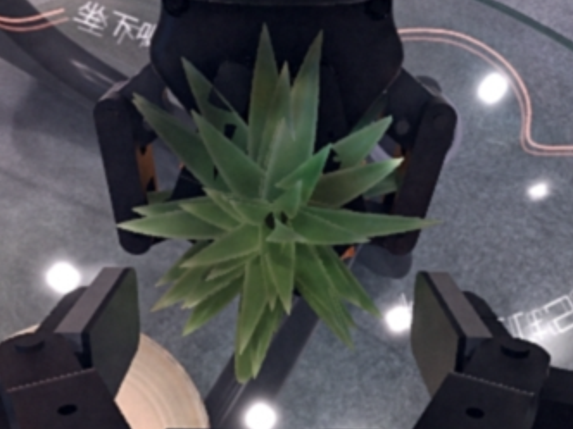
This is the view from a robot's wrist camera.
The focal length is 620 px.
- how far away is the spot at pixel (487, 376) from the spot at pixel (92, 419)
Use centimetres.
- The straight-line distance between the spot at pixel (92, 419) and the spot at pixel (487, 376) is 6.1cm.
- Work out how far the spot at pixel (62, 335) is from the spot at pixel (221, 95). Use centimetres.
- The real-world distance between the spot at pixel (62, 335) and the spot at pixel (221, 95) is approximately 10.8cm.
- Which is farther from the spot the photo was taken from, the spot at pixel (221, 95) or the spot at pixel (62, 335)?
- Of the spot at pixel (221, 95) and the spot at pixel (62, 335), the camera is farther from the spot at pixel (221, 95).
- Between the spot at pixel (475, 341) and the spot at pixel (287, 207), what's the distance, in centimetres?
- Going straight from the spot at pixel (475, 341) to the spot at pixel (287, 207) covers 8.9cm.
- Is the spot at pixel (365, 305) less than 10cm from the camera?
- no
